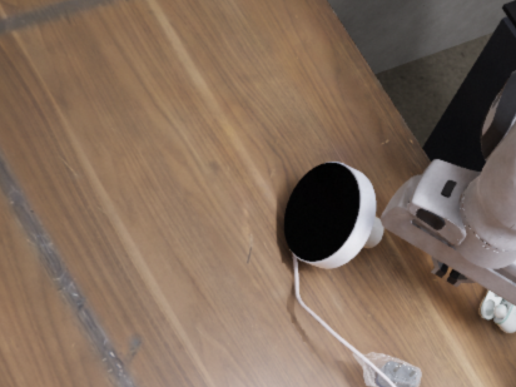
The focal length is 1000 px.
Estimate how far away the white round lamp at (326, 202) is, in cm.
119.4
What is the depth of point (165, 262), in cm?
112.6
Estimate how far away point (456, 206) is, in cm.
100.3
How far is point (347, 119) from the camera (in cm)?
127.4
